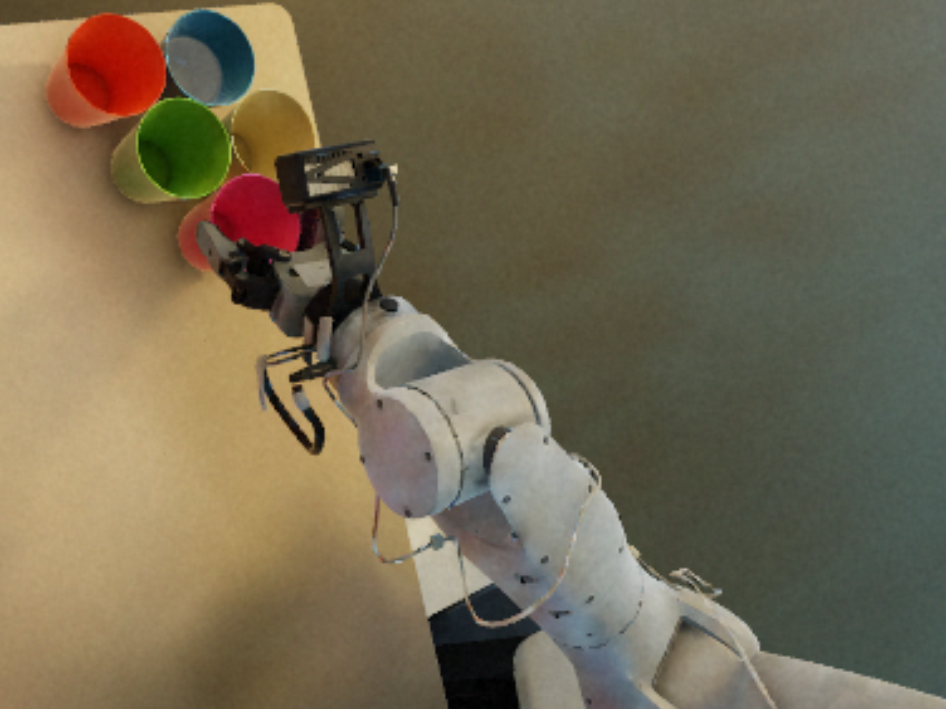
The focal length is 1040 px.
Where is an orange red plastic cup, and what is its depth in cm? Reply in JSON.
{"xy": [99, 51], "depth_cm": 81.7}
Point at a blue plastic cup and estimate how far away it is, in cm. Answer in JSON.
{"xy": [194, 54], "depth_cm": 84.7}
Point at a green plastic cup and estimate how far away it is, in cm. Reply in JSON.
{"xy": [167, 167], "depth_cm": 86.1}
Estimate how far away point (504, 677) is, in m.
1.305
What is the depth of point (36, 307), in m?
0.785
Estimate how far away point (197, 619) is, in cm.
81.2
